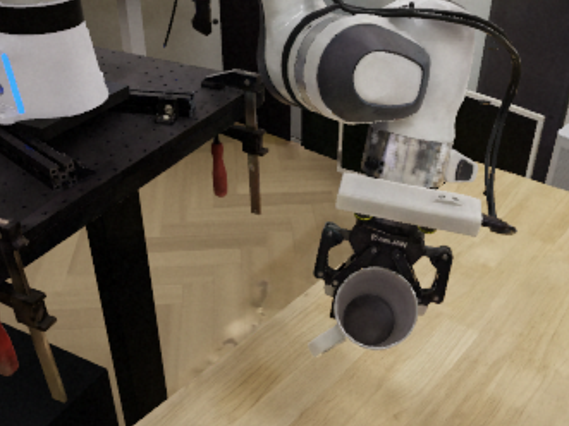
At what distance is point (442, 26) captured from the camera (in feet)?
1.994

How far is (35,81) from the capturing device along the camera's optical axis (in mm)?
846

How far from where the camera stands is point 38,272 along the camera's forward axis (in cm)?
213.4

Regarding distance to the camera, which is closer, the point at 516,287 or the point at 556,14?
the point at 516,287

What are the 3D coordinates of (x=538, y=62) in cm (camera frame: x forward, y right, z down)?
(210.2, 81.7, -48.1)

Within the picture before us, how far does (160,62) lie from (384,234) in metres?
0.649

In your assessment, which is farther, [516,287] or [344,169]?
[344,169]

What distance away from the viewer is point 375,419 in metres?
0.757

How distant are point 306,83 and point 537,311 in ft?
1.747

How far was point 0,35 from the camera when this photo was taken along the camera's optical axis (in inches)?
32.80

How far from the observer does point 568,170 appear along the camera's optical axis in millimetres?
1870

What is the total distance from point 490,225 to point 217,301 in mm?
1482

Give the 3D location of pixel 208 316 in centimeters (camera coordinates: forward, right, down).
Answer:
(194.7, -22.1, 30.7)

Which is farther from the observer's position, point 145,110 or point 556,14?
point 556,14

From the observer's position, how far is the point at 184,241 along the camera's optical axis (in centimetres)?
228.6

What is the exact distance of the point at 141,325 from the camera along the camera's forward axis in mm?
1050

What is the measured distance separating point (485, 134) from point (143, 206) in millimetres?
1248
